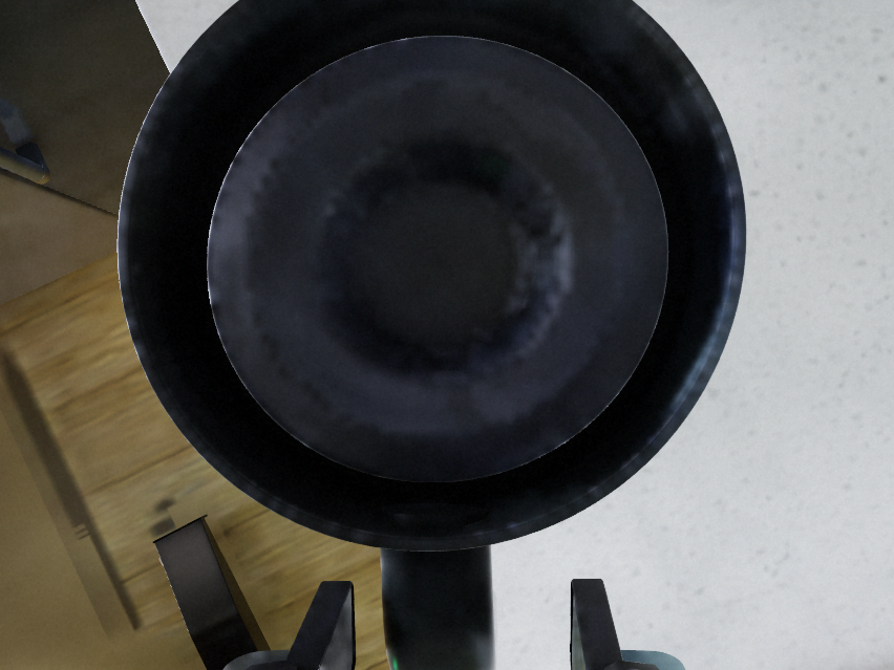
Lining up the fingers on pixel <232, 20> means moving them 5cm to the left and 13cm up.
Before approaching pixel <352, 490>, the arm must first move 3cm to the left and 3cm up.
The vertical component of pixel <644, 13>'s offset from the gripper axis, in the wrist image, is 13cm up.
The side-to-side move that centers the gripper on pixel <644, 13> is 4cm to the right.
